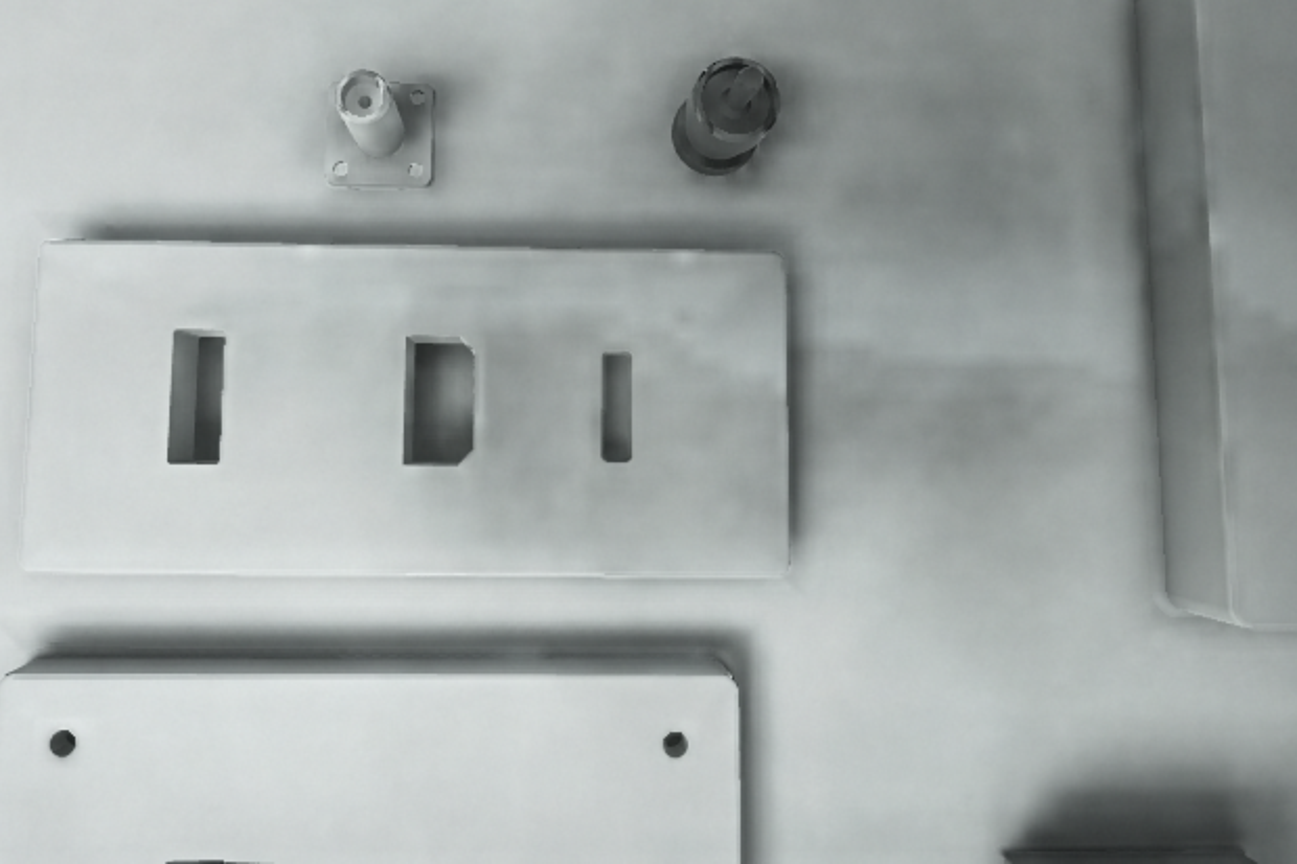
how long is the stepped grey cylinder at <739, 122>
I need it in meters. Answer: 0.02 m.
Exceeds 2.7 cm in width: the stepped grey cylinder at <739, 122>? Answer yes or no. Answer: no
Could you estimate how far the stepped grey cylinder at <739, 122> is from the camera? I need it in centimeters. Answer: That's 12 cm.
